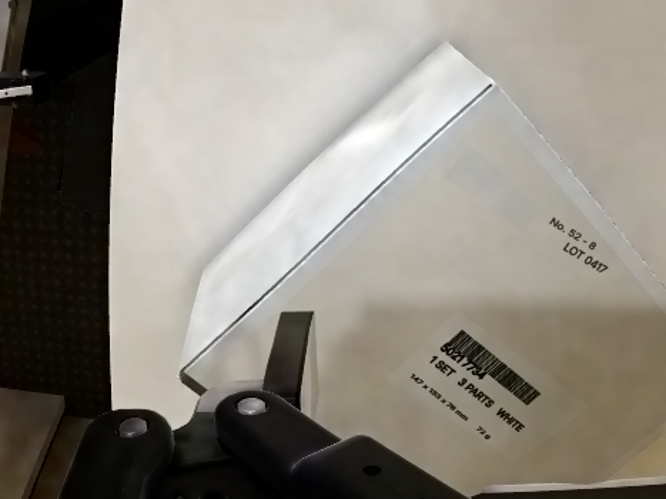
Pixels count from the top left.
[INFO] lens-to-pixel <467, 478> distance: 25.2 cm.
[INFO] pixel <465, 83> camera depth: 21.4 cm.
[INFO] pixel <79, 139> z distance from camera: 111.3 cm.
[INFO] farther one between pixel <12, 414> and pixel <431, 224>: Pixel <12, 414>.
[INFO] pixel <524, 375> depth (from camera): 23.5 cm.
[INFO] estimated 3D distance, pixel <524, 375> to pixel <431, 224>: 6.5 cm.
[INFO] pixel <12, 414>–pixel <465, 83> distance: 136.1 cm.
[INFO] real distance pixel <467, 478> to pixel <655, 67>: 17.9 cm.
